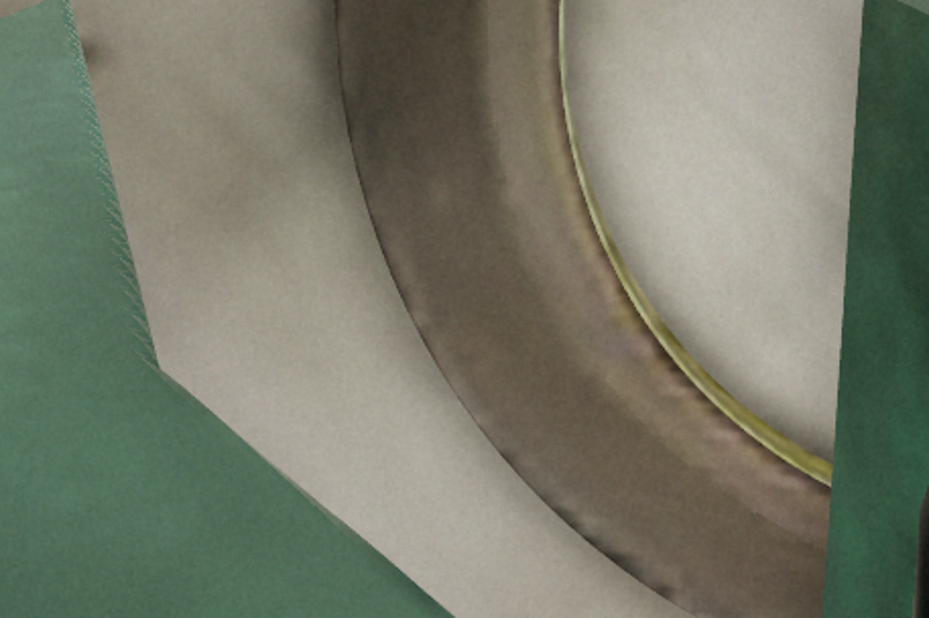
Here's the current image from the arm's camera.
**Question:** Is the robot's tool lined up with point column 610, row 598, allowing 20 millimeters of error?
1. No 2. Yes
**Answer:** 1

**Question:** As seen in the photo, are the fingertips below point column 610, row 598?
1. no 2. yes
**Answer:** 1

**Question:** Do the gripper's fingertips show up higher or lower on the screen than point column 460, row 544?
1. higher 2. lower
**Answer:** 1

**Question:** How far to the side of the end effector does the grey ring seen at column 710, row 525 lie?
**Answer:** 13 millimeters right

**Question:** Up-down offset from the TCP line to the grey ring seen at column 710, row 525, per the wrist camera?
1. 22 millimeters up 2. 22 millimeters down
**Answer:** 2

